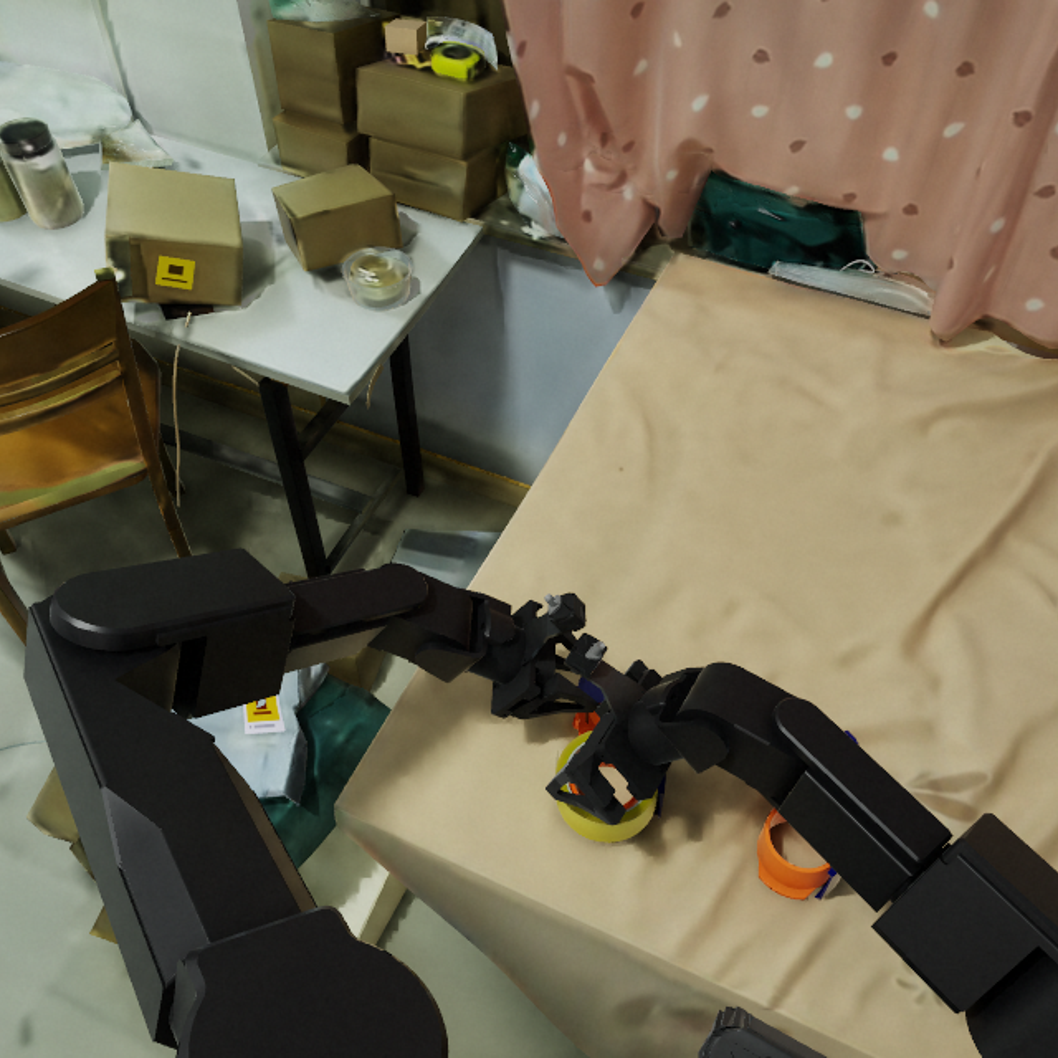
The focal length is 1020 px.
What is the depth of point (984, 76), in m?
1.186
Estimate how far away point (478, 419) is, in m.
2.088
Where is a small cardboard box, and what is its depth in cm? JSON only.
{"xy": [324, 205], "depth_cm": 154.5}
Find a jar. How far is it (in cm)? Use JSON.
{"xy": [38, 162], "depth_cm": 158.4}
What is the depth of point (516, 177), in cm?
164.2
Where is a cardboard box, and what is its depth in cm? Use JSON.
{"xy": [151, 238], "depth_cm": 143.3}
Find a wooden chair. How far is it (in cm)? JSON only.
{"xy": [68, 399], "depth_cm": 143.5}
